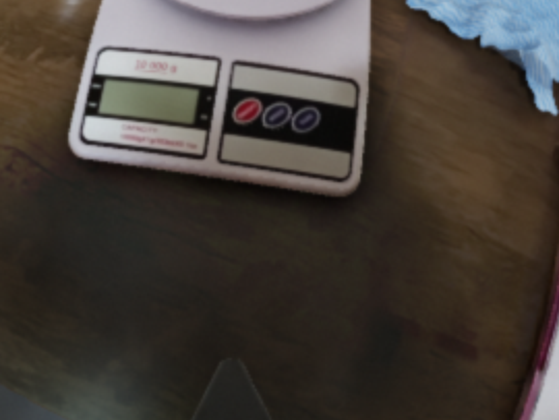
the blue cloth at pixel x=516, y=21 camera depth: 24 centimetres.
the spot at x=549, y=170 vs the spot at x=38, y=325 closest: The spot at x=38, y=325.
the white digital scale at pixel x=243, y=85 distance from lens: 22 centimetres.
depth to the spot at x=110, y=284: 22 centimetres.
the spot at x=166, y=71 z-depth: 22 centimetres.
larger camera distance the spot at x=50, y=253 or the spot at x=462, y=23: The spot at x=462, y=23.
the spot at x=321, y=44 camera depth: 23 centimetres.
